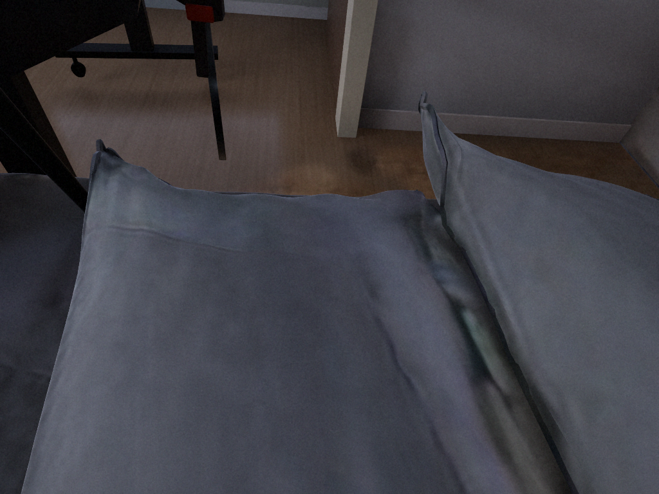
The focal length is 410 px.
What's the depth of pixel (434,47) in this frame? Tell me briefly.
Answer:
About 1.44 m from the camera.
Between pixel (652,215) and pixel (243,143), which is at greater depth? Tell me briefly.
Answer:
The more distant is pixel (243,143).
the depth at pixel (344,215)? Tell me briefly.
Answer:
Roughly 0.42 m from the viewpoint.
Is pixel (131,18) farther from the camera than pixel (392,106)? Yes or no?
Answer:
no
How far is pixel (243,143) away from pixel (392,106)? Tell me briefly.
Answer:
Approximately 0.60 m.
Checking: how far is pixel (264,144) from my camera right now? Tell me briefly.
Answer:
Roughly 1.54 m.
